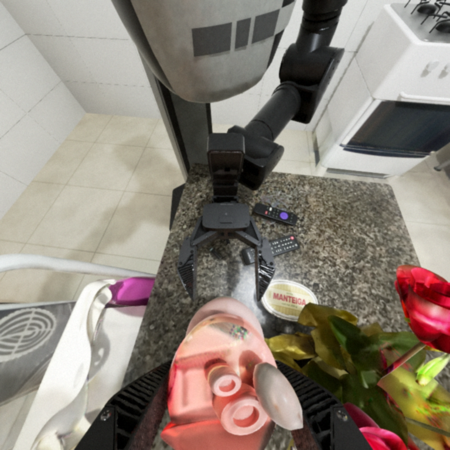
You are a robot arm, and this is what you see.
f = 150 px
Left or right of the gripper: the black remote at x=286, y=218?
right
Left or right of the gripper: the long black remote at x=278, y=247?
right
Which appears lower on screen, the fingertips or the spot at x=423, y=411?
The spot at x=423, y=411
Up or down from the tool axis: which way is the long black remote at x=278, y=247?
up
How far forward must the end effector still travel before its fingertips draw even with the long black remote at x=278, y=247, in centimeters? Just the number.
27.4
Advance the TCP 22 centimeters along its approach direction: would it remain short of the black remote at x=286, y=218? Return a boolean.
True
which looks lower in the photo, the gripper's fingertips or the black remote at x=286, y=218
The gripper's fingertips
